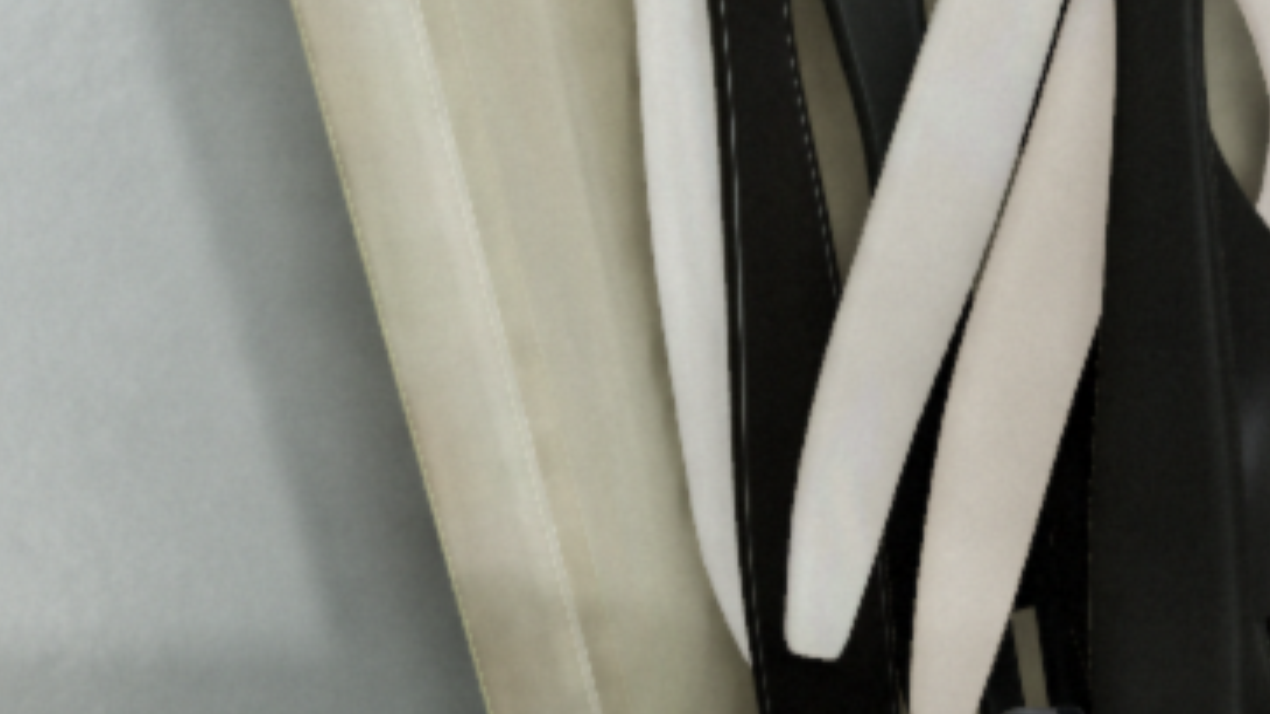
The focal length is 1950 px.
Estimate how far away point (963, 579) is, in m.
0.169
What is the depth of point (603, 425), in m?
0.144
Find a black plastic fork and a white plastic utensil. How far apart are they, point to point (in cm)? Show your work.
Black plastic fork: pixel (1180, 680), depth ≈ 16.6 cm
White plastic utensil: pixel (1065, 201), depth ≈ 16.3 cm
Gap across the image ≈ 4.2 cm
Depth gap = 16.6 − 16.3 = 0.3 cm
Total distance = √(gap across the image² + depth gap²) = √(4.2² + 0.3²) = 4.2 cm
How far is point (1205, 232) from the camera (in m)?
0.158
